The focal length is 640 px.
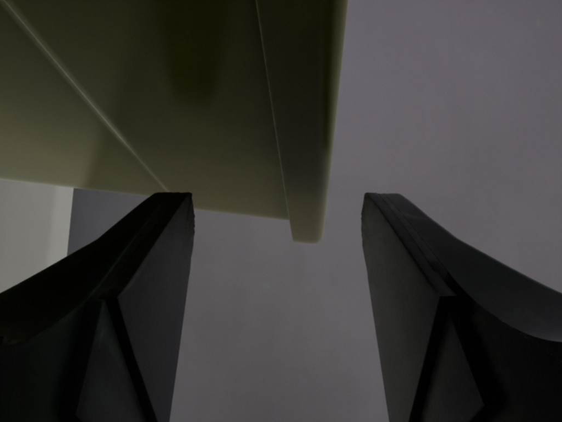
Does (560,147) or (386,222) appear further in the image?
(560,147)

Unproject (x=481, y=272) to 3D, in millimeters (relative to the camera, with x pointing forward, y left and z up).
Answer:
(99, -31, -9)

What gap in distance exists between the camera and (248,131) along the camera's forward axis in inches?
5.48

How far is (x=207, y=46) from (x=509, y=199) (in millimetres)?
369

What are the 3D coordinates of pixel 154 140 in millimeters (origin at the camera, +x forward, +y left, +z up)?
(153, 30, 17)

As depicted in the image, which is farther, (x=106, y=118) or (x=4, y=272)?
(x=4, y=272)

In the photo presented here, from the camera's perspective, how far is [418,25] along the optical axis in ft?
1.531

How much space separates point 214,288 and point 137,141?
0.915 feet

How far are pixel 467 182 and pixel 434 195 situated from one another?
0.080 ft

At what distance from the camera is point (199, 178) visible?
0.183 m

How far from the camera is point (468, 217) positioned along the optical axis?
0.430 metres

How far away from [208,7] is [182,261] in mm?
65

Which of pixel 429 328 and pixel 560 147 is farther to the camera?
pixel 560 147

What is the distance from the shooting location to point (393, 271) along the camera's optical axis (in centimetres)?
12.0

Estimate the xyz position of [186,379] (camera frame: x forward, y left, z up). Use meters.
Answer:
(0.413, 0.060, -0.108)

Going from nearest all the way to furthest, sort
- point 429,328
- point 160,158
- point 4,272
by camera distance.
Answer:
point 429,328
point 160,158
point 4,272

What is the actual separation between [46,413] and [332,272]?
35.6cm

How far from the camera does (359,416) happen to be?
402 millimetres

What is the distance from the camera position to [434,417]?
104 mm

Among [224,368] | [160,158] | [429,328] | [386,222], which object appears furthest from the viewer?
[224,368]

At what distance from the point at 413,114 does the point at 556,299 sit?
0.375 meters

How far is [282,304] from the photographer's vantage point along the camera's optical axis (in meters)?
0.421

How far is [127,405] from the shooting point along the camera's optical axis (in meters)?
0.106
